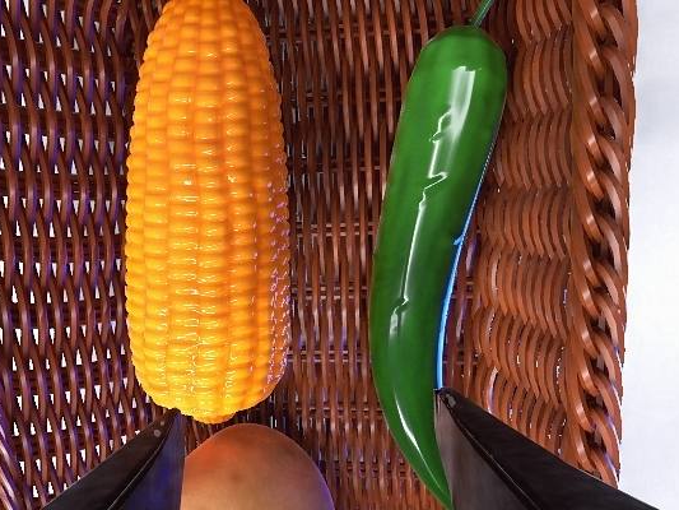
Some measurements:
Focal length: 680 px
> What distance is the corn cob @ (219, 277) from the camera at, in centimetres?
about 19.5 centimetres
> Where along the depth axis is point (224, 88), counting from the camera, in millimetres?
about 191 millimetres
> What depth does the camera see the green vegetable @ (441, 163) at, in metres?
about 0.192 metres
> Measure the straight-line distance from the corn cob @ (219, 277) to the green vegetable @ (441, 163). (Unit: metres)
about 0.071 metres
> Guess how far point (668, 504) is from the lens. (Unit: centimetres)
about 24.4 centimetres
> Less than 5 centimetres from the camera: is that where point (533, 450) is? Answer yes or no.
no
